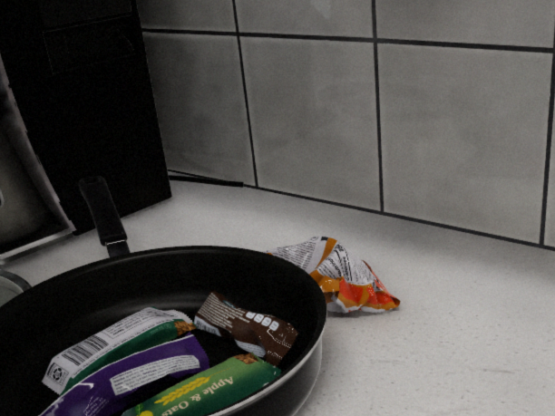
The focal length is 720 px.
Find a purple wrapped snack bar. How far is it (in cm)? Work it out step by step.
Position in the image: (141, 372)
Edge pixels: (109, 364), (130, 403)
Span in pixels = √((130 − 109)² + (403 − 364)²) = 44 px
Physical span ≈ 3.4 cm
Distance from the camera = focal length × physical span / span in pixels = 720 × 3.4 / 44 = 55.6 cm
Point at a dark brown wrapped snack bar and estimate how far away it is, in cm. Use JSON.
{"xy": [263, 340], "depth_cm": 59.0}
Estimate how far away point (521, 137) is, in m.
0.726
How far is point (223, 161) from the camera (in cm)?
100.0
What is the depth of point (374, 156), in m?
0.846
